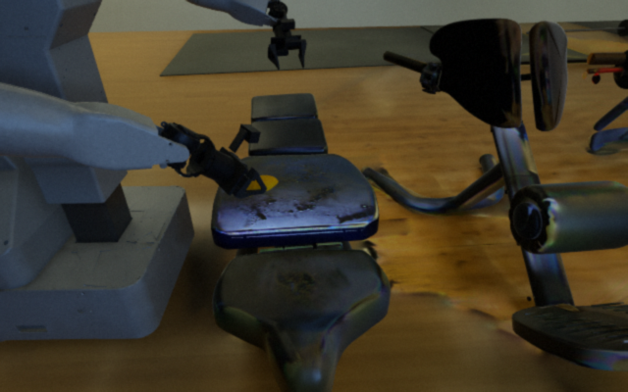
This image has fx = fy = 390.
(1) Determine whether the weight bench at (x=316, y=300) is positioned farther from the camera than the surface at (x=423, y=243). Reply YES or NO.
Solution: NO
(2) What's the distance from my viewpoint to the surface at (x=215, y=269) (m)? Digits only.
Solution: 1.377
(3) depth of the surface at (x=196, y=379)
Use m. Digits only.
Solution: 1.029
